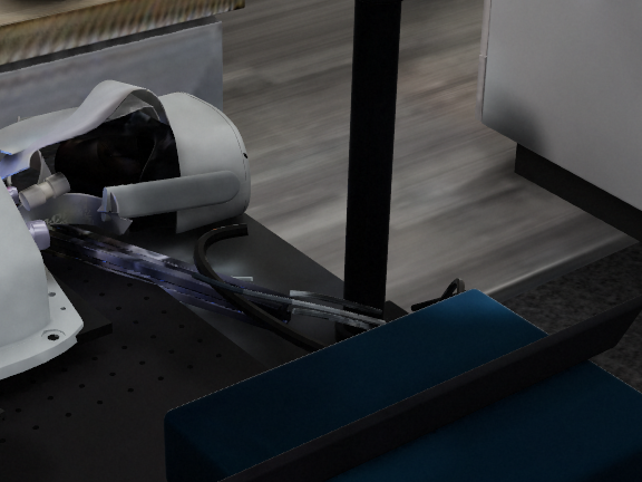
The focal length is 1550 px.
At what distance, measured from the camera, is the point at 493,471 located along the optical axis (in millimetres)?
797

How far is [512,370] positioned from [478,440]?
1.86 inches

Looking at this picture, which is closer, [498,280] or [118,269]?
[118,269]

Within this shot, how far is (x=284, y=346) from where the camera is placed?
119.0 cm

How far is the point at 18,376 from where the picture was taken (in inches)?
44.43

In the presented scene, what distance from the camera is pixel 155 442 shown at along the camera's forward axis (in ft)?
3.485

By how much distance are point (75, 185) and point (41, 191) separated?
0.209 metres

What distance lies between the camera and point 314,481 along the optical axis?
779mm

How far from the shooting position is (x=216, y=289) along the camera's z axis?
1132 mm

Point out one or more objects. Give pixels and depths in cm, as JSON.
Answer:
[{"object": "blue case", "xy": [605, 460], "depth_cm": 81.0}, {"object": "white curved shell", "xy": [122, 124], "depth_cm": 135.7}]

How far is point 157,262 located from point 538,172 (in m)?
1.878

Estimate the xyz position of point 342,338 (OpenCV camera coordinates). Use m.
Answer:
(0.017, 0.075, 1.183)

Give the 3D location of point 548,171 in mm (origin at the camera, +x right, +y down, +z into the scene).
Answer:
(445, -136, 3013)

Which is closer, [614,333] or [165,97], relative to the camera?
[614,333]

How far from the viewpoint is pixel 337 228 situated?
288.9 centimetres

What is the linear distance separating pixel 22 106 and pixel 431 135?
1.821m

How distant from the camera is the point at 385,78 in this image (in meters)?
1.078
